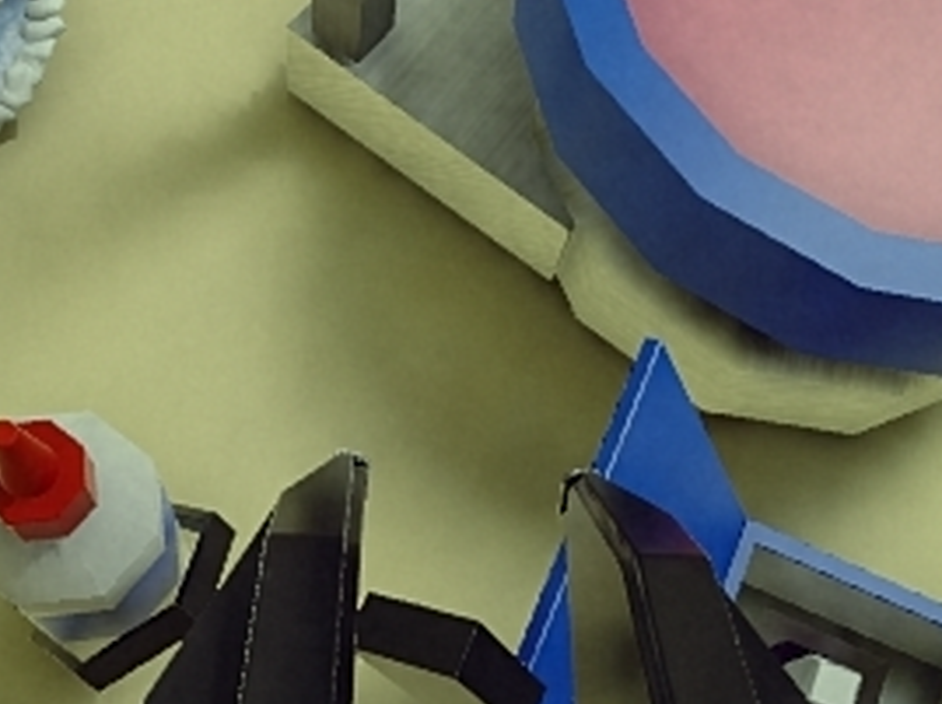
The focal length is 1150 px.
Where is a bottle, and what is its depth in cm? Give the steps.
Position in the image: (85, 485)
Edges: (21, 610), (150, 457)
Apparent size = sqrt((150 - 21)**2 + (610 - 457)**2) = 200 px
Actual size ~ 3.2 cm
Distance = focal length * actual size / apparent size = 1150 * 3.2 / 200 = 18.4 cm
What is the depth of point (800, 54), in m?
0.223
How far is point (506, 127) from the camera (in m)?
0.266
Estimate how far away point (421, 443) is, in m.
0.267
